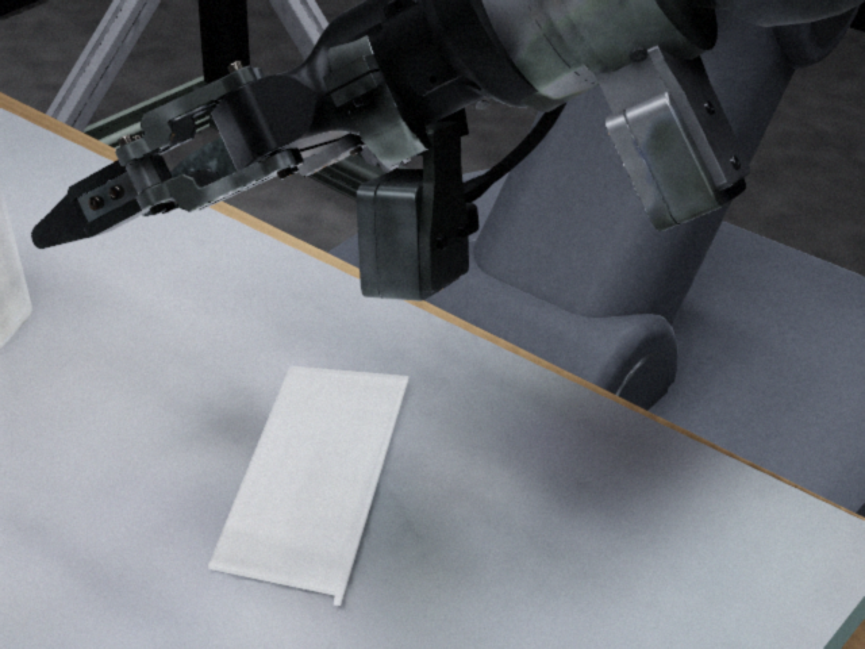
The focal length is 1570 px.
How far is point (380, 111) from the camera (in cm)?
53.5
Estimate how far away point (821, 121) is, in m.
2.265
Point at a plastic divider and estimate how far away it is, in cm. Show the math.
Position in the image: (322, 417)
Edge pixels: (253, 456), (374, 492)
Apparent span = √((374 - 253)² + (492 - 456)²) = 126 px
True span ≈ 5.4 cm
Distance from the camera = focal length × true span / apparent span = 1570 × 5.4 / 126 = 67.3 cm
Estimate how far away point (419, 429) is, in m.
0.671
